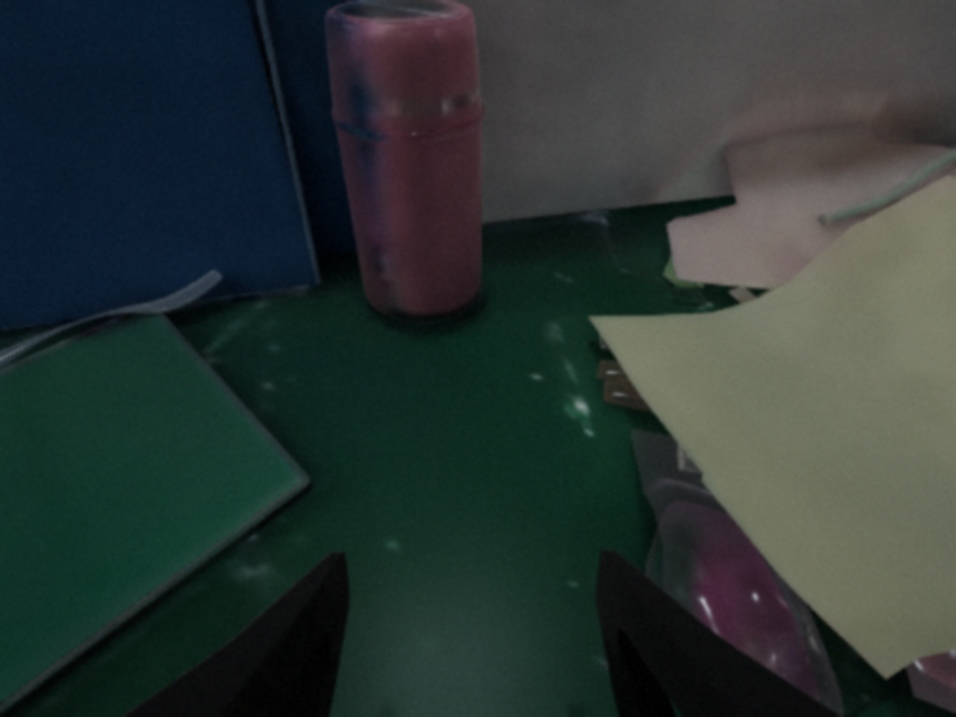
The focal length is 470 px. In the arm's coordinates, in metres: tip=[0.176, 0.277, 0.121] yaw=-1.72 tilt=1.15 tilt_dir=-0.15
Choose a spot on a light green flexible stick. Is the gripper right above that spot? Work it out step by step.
Light green flexible stick: at (908, 182)
Going straight down, the gripper lands at: (471, 662)
Error right in the picture: about 0.316 m
Error up in the picture: about 0.282 m
Picture right, in the arm's axes = (cos(yaw), sin(yaw)) = (cos(-1.72), sin(-1.72)) = (-0.149, -0.989)
Picture up, in the arm's axes = (-sin(yaw), cos(yaw)) = (0.989, -0.149)
Move = error right * picture right + error up * picture up = 0.316 * (-0.149, -0.989) + 0.282 * (0.989, -0.149) = (0.232, -0.355) m
Goal = tip + move = (0.176, 0.277) + (0.232, -0.355) = (0.408, -0.078) m
Distance to move = sqrt(0.232^2 + (-0.355)^2) = 0.424 m
Lined up (within 0.02 m)? 0.424 >= 0.02, so no
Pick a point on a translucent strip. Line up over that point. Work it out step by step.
Translucent strip: at (6, 355)
Going straight down, the gripper lands at: (471, 662)
Error right in the picture: about -0.237 m
Error up in the picture: about 0.137 m
Picture right, in the arm's axes = (cos(yaw), sin(yaw)) = (cos(-1.72), sin(-1.72)) = (-0.149, -0.989)
Picture up, in the arm's axes = (-sin(yaw), cos(yaw)) = (0.989, -0.149)
Move = error right * picture right + error up * picture up = -0.237 * (-0.149, -0.989) + 0.137 * (0.989, -0.149) = (0.171, 0.214) m
Goal = tip + move = (0.176, 0.277) + (0.171, 0.214) = (0.347, 0.491) m
Distance to move = sqrt(0.171^2 + 0.214^2) = 0.274 m
Lined up before the move (within 0.02 m)? 0.274 >= 0.02, so no
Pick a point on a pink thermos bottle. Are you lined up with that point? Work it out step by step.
Pink thermos bottle: at (419, 273)
Going straight down, the gripper lands at: (471, 662)
Error right in the picture: about -0.027 m
Error up in the picture: about 0.171 m
Picture right, in the arm's axes = (cos(yaw), sin(yaw)) = (cos(-1.72), sin(-1.72)) = (-0.149, -0.989)
Picture up, in the arm's axes = (-sin(yaw), cos(yaw)) = (0.989, -0.149)
Move = error right * picture right + error up * picture up = -0.027 * (-0.149, -0.989) + 0.171 * (0.989, -0.149) = (0.173, 0.001) m
Goal = tip + move = (0.176, 0.277) + (0.173, 0.001) = (0.349, 0.278) m
Distance to move = sqrt(0.173^2 + 0.001^2) = 0.173 m
Lined up (within 0.02 m)? 0.173 >= 0.02, so no
